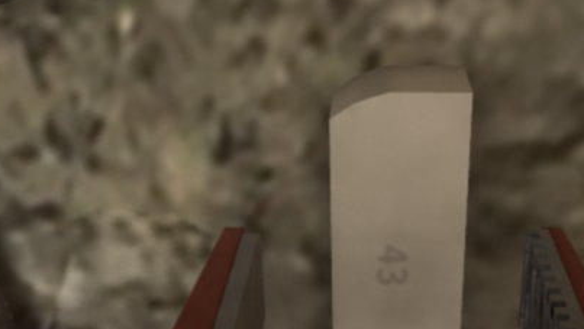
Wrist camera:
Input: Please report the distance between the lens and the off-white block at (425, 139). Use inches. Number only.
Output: 6.2
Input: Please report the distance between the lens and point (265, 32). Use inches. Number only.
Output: 6.8
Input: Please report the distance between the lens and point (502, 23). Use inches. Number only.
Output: 6.6
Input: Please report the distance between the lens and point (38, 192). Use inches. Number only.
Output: 7.4
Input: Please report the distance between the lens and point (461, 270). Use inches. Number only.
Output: 6.5
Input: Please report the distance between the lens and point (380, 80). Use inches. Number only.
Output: 6.4
